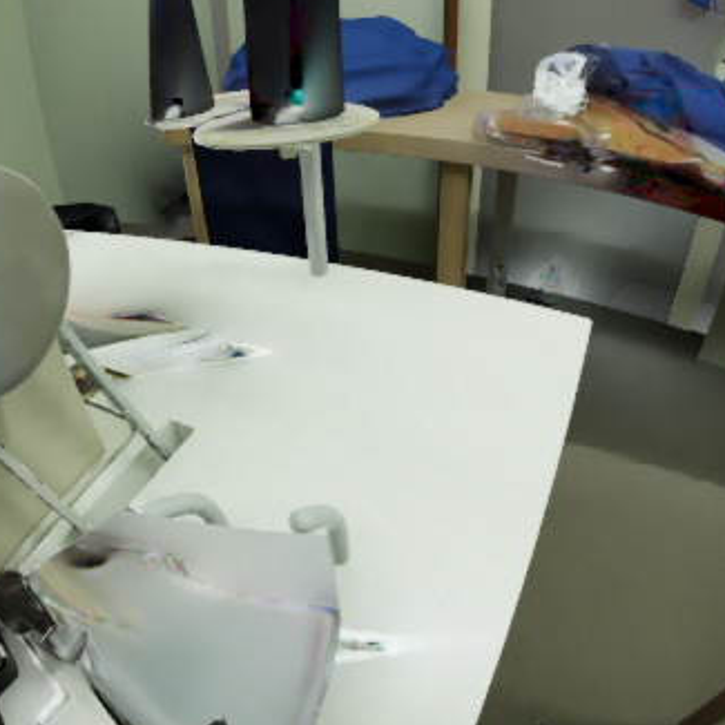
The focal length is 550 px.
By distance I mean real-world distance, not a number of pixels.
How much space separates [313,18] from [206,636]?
11.66 inches

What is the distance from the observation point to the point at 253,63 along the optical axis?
28.1cm

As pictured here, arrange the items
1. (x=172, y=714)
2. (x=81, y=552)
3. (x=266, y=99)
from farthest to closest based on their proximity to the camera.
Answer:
(x=266, y=99), (x=81, y=552), (x=172, y=714)

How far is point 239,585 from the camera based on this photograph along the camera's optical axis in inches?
7.20

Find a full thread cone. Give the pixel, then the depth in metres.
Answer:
[288, 25], 0.260 metres

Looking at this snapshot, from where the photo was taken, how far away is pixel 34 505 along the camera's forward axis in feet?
0.871

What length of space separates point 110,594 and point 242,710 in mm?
70

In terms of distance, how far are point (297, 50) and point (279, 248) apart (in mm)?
962

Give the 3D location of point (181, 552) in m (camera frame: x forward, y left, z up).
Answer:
(0.194, 0.070, -0.070)

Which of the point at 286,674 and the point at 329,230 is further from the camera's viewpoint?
the point at 329,230

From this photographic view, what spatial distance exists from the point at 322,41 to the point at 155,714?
0.323m

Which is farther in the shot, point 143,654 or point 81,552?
point 81,552

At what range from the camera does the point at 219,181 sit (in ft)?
3.911

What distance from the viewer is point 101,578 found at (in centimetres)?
18.8

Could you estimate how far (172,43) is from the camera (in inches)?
12.48

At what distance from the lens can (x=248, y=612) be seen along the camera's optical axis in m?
0.176

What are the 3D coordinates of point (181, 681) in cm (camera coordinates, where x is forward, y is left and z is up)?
(16.3, 6.5, -10.8)

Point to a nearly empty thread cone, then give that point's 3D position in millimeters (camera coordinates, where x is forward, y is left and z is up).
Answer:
[175, 54], at (322, 127, 209)

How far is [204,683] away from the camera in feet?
0.529
